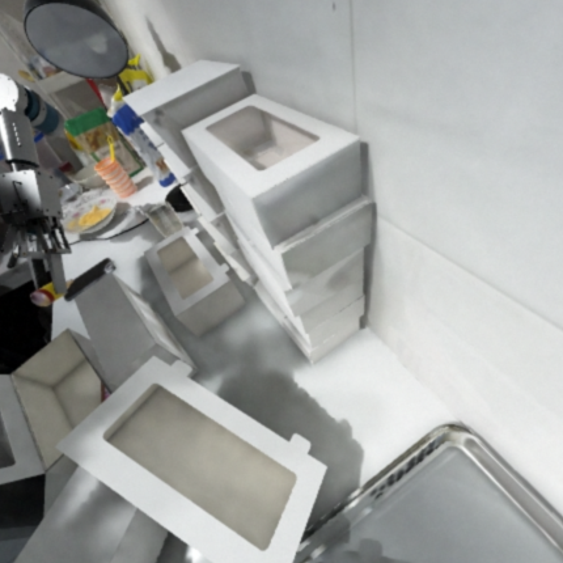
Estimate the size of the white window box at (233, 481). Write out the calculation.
Real size ≈ 25.2 cm
Endpoints: (112, 393), (303, 533)
Apparent size = sqrt((303 - 112)^2 + (533 - 393)^2) = 237 px
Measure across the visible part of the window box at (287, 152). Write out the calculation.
Real size ≈ 13.6 cm
Endpoints: (221, 193), (334, 125)
Apparent size = sqrt((334 - 221)^2 + (193 - 125)^2) = 132 px
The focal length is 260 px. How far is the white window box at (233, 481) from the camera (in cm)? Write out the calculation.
Distance from the camera = focal length * real size / apparent size = 260 * 25.2 / 237 = 27.6 cm
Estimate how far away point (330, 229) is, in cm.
25.0
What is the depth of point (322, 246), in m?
0.260
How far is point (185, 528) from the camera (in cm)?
24.4
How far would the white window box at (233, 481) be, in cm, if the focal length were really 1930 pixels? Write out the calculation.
Distance from the camera = focal length * real size / apparent size = 1930 * 25.2 / 237 = 205.2 cm
